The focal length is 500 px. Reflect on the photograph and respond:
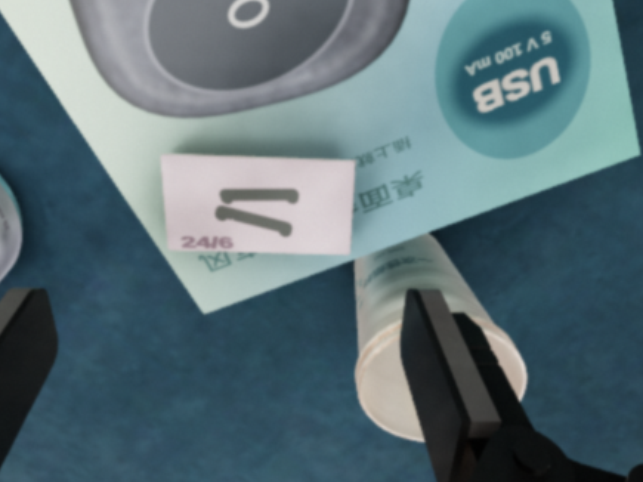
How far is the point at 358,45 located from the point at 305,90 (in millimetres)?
21

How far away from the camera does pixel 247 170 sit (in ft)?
0.48

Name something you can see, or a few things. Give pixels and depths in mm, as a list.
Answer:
- small white box (237, 201): 152 mm
- clear jar (0, 244): 250 mm

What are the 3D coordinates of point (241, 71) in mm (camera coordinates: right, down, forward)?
(-25, -54, 145)

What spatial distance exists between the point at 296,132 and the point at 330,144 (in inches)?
0.46

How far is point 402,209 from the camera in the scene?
17.7cm

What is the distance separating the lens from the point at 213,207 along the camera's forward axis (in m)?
0.15

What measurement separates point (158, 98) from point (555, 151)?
128 mm

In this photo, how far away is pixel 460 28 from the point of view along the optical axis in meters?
0.14

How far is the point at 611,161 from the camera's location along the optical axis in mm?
172

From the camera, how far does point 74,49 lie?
0.452 feet

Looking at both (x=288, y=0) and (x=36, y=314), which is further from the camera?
(x=288, y=0)

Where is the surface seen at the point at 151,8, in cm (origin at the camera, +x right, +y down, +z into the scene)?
(-5.0, -7.0, 13.3)

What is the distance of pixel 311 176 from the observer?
0.487ft

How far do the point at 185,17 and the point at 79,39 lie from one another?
33mm

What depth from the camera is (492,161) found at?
16.9 cm
